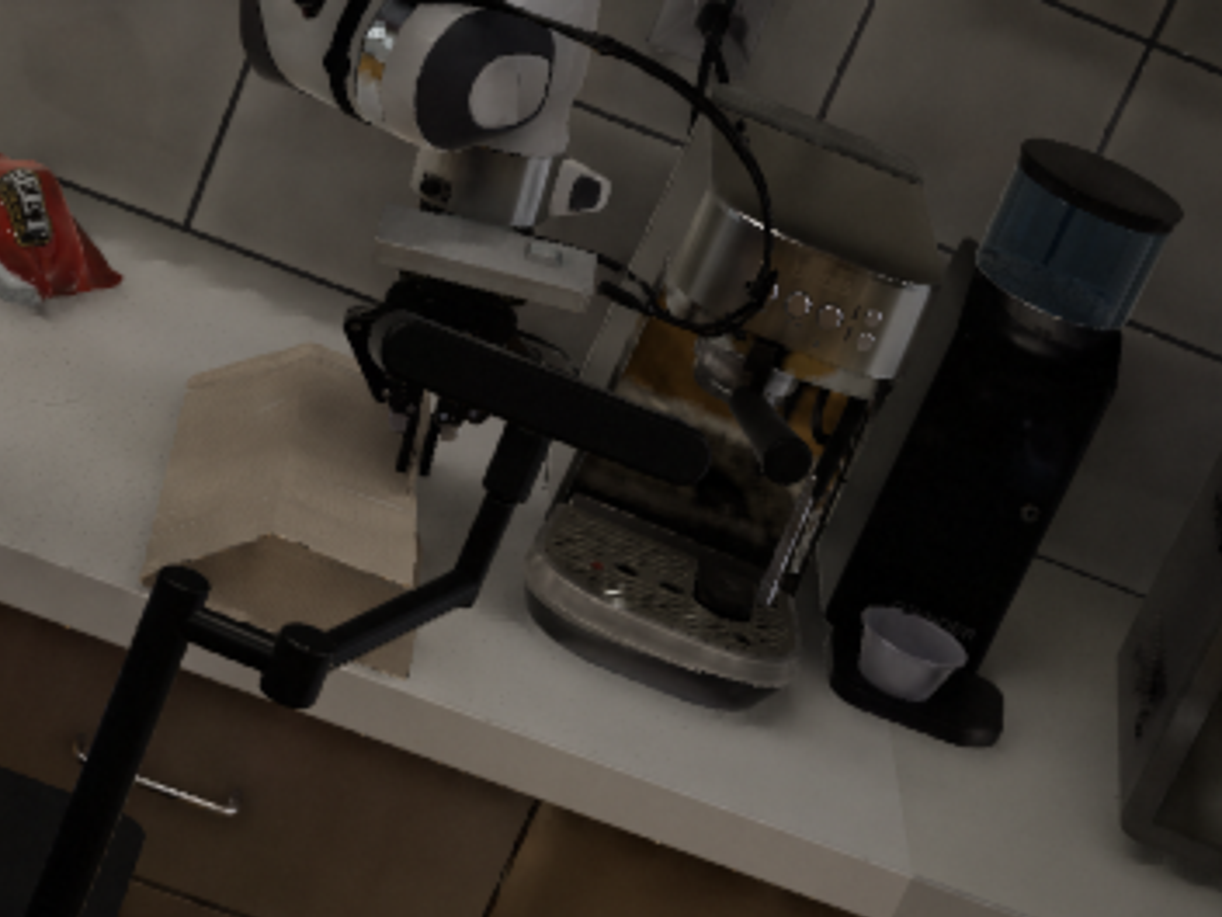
Query: How far should the jaws open to grab the plastic cup at (890, 637)?
Result: approximately 6 centimetres
Query: Estimate how far from the lens the plastic cup at (890, 637) is.
Result: approximately 248 centimetres
